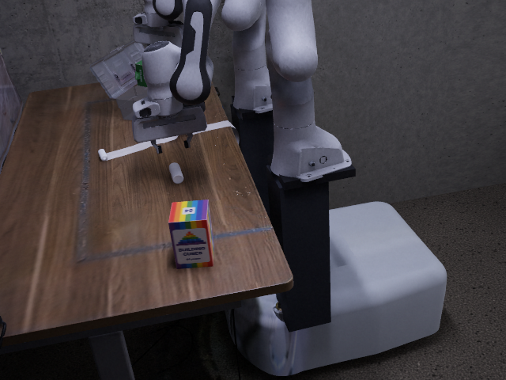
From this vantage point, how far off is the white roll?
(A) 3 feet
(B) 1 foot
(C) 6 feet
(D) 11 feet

(C)

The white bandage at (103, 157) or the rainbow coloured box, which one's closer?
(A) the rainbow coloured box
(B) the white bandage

(A)

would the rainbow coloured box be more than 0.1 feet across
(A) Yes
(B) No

(A)

